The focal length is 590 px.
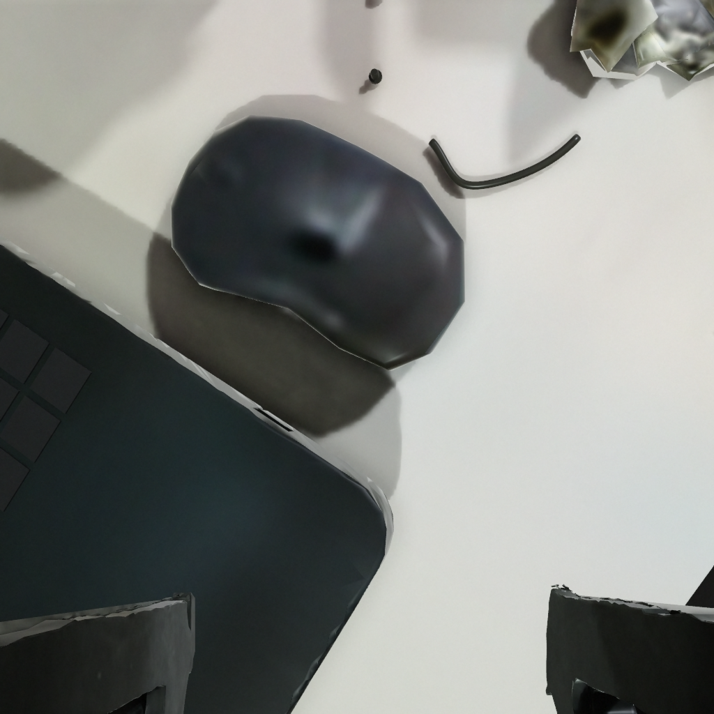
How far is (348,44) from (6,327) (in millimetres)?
157

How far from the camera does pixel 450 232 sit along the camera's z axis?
0.18 meters

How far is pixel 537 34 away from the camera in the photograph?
0.21 metres

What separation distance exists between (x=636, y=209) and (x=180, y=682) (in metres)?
0.19

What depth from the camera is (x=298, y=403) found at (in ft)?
0.70

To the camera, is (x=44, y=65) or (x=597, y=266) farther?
(x=44, y=65)

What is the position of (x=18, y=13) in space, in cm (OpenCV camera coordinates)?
(-14.1, -14.3, 24.7)

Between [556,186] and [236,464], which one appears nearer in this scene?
[236,464]

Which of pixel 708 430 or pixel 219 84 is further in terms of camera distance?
pixel 219 84

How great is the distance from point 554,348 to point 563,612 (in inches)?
5.23

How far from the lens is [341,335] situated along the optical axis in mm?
184

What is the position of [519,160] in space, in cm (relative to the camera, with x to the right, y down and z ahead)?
(5.7, -6.9, 20.6)

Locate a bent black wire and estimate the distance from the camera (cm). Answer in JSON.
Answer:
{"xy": [461, 183], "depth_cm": 20.6}

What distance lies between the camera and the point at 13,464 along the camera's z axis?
0.19 m

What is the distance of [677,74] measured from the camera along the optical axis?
198 millimetres

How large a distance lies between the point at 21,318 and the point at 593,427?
7.58 inches

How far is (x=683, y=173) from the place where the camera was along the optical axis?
0.643 feet

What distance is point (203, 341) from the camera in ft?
0.73
